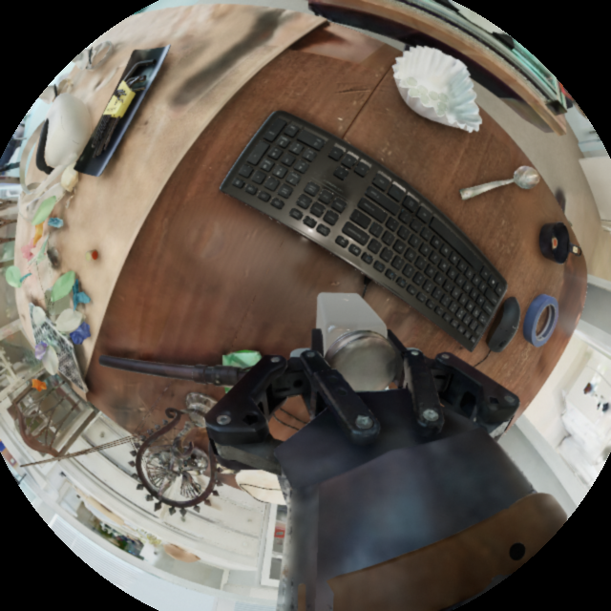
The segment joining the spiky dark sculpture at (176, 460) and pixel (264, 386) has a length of 28.8 centimeters.
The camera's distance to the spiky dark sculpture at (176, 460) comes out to 24.5 centimeters.
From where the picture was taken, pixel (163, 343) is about 34.9 centimeters away.
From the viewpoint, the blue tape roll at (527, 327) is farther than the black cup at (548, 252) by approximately 5.9 centimeters.
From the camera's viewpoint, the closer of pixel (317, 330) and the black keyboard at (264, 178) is pixel (317, 330).
